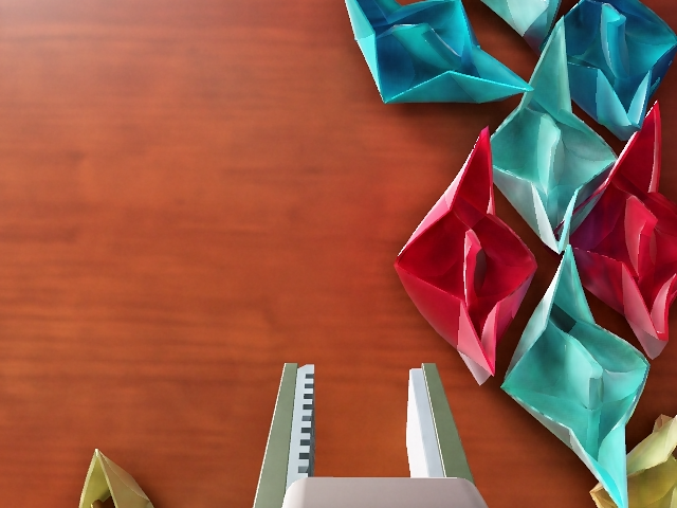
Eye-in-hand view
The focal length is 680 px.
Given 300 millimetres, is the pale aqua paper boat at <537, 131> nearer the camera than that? Yes
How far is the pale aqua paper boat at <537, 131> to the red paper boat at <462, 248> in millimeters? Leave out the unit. 47
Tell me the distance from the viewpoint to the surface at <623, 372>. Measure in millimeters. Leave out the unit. 210
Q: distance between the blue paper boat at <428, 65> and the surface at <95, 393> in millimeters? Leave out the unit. 156
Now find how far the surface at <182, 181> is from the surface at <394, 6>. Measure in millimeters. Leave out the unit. 93
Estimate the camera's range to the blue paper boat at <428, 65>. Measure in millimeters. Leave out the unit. 231
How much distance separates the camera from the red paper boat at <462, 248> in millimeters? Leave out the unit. 216
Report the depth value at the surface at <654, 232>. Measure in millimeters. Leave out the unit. 218
